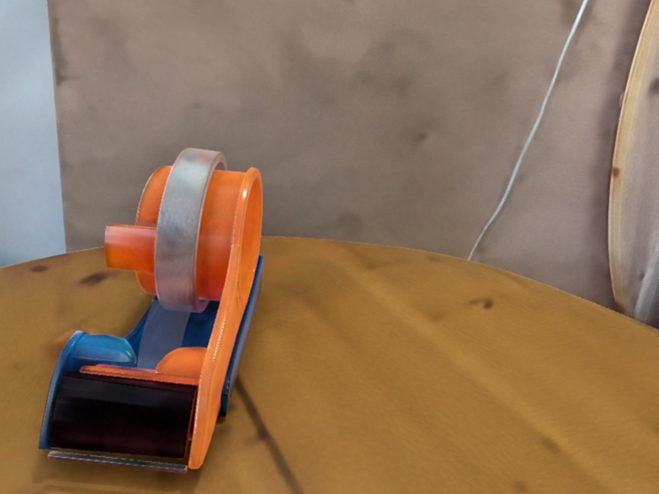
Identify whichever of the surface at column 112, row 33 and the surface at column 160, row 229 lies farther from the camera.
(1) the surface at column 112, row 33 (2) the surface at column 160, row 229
(1)

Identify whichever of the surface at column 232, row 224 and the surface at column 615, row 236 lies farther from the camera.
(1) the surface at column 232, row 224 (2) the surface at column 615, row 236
(2)

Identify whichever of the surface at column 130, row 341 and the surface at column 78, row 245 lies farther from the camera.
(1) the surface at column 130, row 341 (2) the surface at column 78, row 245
(2)

